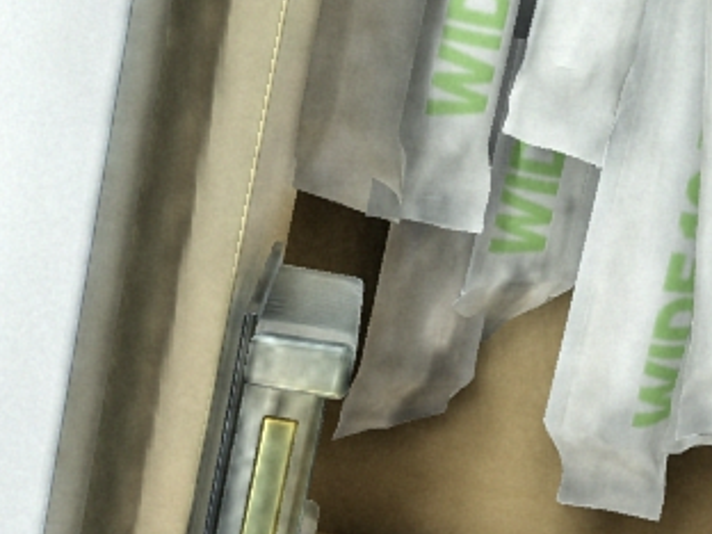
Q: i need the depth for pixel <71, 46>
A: 164 mm
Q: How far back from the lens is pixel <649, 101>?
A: 239 mm
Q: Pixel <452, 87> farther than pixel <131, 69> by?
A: 66 mm
